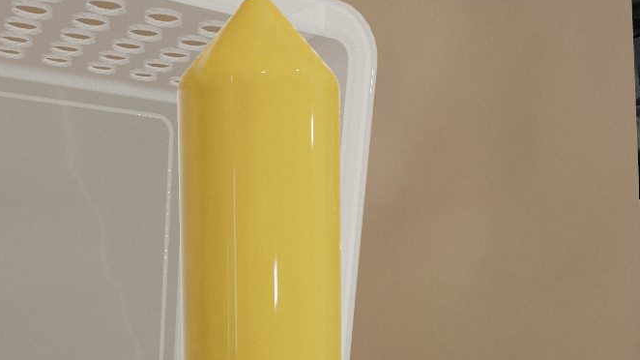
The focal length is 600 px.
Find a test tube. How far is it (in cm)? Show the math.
Position in the image: (284, 287)
Opposite edges: (180, 304), (341, 302)
Size in the image = sqrt((341 - 180)**2 + (304 - 302)**2) = 161 px
Actual size ~ 2.6 cm
Depth = focal length * actual size / size in the image = 600 * 2.6 / 161 = 9.7 cm
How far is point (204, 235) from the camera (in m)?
0.092
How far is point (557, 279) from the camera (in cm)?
31.1
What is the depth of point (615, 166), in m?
0.324
